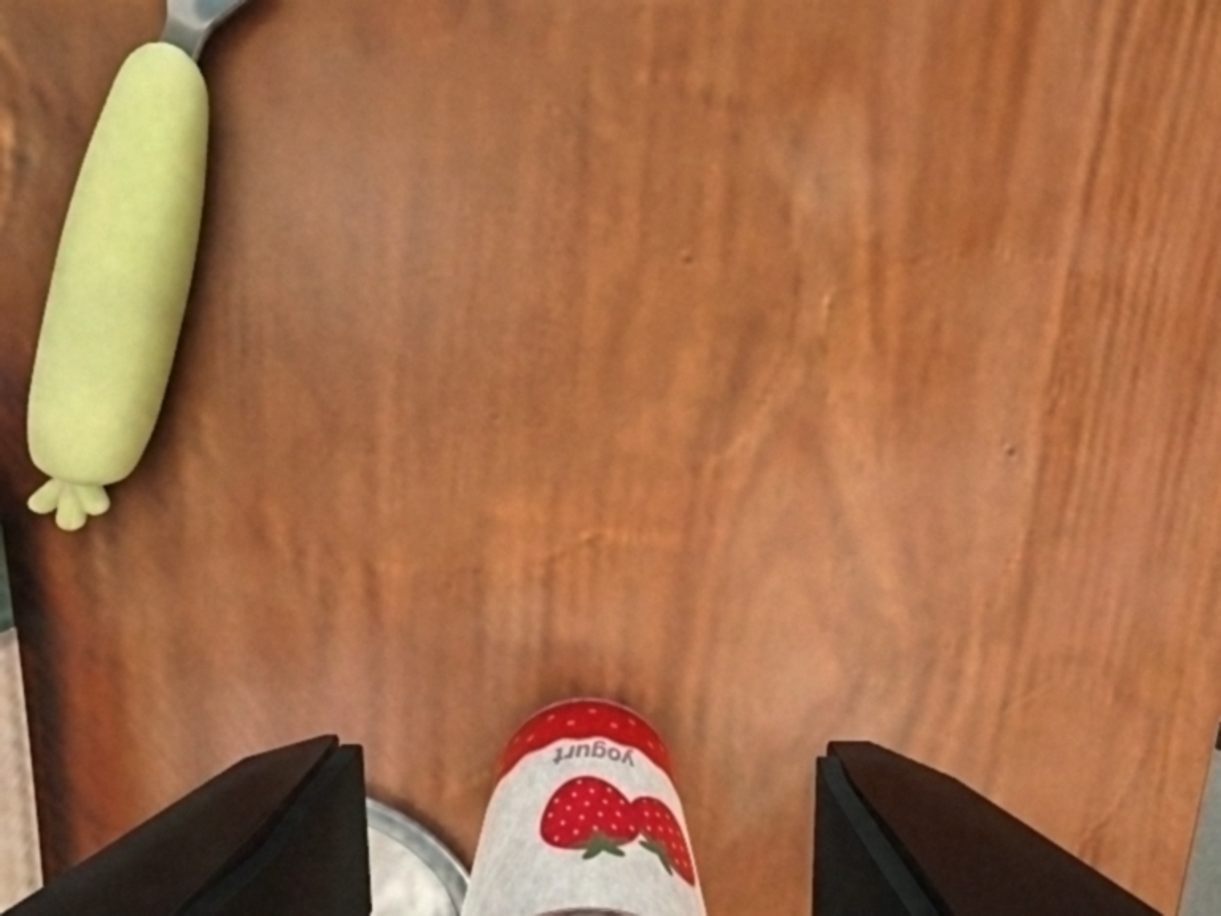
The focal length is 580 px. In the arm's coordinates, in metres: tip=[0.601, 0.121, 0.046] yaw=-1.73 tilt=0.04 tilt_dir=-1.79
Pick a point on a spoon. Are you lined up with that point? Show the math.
Spoon: pixel (153, 207)
Going straight down, the gripper lands at: (586, 597)
Error right in the image ≈ -0.083 m
Error up in the image ≈ 0.085 m
Image right, in the arm's axes = (cos(yaw), sin(yaw)) = (cos(-1.73), sin(-1.73)) = (-0.159, -0.987)
Image up, in the arm's axes = (-sin(yaw), cos(yaw)) = (0.987, -0.159)
Move = error right * image right + error up * image up = -0.083 * (-0.159, -0.987) + 0.085 * (0.987, -0.159) = (0.097, 0.068) m
Target = tip + move = (0.601, 0.121) + (0.097, 0.068) = (0.698, 0.189) m
Distance to move = sqrt(0.097^2 + 0.068^2) = 0.118 m
Lined up (within 0.02 m)? 0.118 >= 0.02, so no
